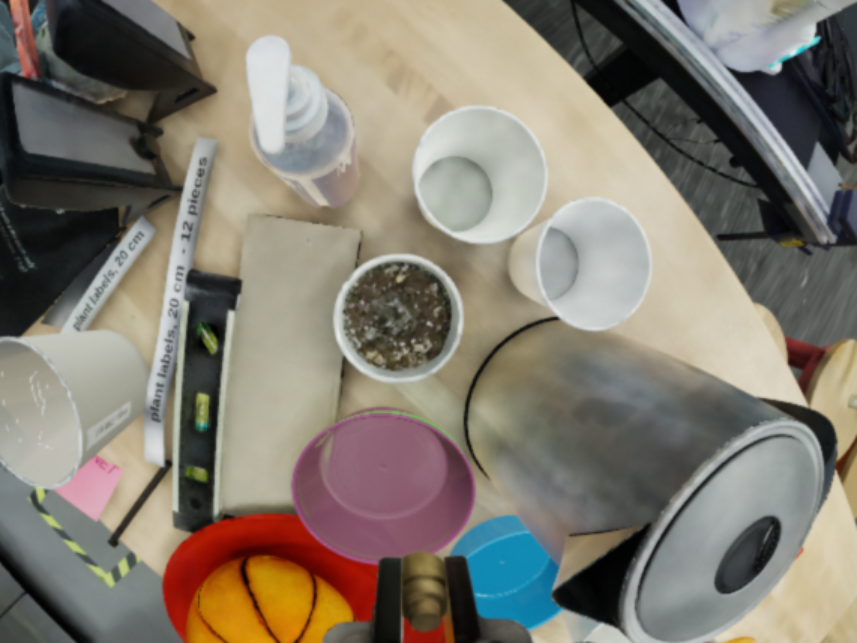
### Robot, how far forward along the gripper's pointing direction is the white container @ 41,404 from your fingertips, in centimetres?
~14.0 cm

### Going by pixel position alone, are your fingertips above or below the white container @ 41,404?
below

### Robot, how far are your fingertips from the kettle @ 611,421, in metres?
~0.111 m

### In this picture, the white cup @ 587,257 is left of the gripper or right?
right

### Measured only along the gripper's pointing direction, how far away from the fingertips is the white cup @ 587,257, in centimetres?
~21.3 cm

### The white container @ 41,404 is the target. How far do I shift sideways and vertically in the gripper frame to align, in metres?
0.284 m left / 0.019 m down

